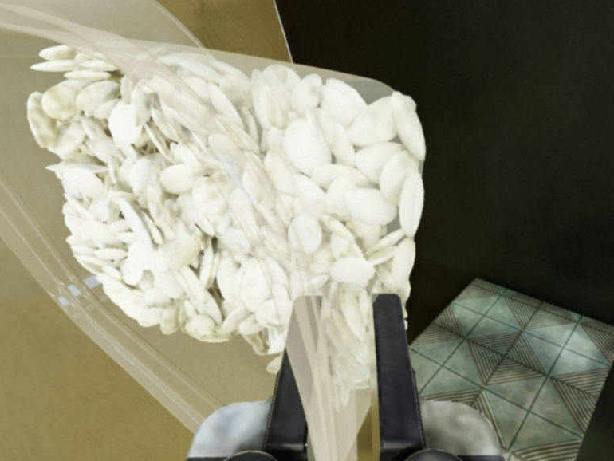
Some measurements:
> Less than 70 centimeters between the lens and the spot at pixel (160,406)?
yes
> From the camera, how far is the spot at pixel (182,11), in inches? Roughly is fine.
12 inches, roughly.
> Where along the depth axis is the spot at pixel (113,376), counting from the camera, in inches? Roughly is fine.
About 10 inches from the camera.
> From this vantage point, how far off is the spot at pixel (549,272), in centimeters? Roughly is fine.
23 centimeters.
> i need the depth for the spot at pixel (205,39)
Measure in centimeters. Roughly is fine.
Roughly 31 centimeters from the viewpoint.
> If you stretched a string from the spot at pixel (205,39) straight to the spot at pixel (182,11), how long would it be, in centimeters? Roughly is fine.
approx 2 centimeters
